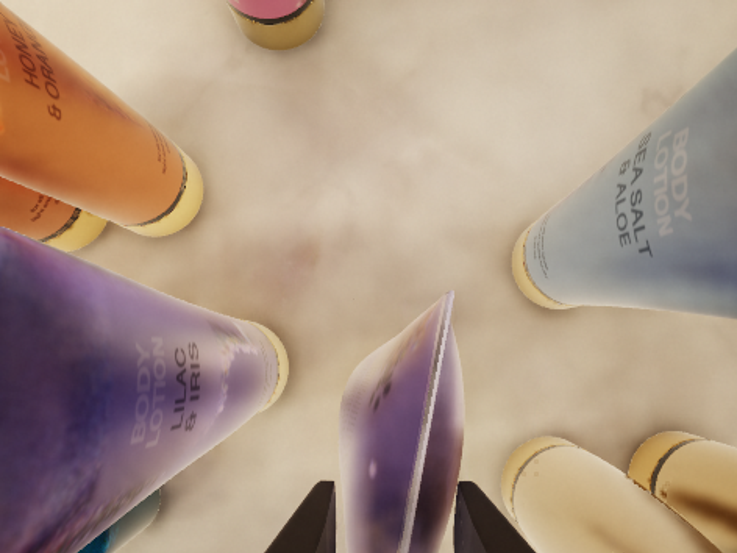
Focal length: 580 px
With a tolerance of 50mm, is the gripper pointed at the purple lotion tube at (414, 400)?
Yes

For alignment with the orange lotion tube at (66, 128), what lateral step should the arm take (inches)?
3.9in left

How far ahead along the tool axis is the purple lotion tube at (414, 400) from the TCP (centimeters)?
~0.6cm

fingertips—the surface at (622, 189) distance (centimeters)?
~12.0cm

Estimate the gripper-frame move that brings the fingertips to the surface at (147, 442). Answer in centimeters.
6.1cm left, 1.4cm down, 3.7cm forward

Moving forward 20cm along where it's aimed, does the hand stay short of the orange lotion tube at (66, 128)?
No

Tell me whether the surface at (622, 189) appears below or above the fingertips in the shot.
Above

